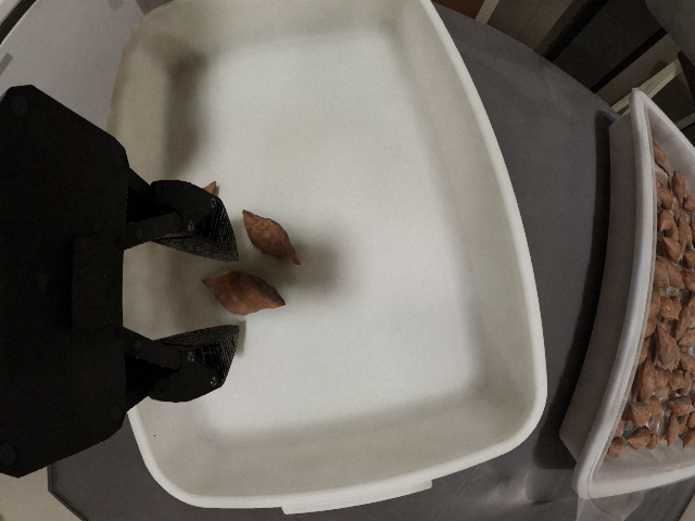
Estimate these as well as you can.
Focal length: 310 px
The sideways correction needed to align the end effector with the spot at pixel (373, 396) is 91 millimetres right.
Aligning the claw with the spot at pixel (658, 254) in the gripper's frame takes 416 millimetres right and 31 millimetres up.
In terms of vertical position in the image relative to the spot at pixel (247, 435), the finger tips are further up.
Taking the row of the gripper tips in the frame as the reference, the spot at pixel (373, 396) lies below it.
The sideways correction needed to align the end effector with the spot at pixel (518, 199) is 221 millimetres right.
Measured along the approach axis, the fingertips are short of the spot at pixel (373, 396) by 36 millimetres.
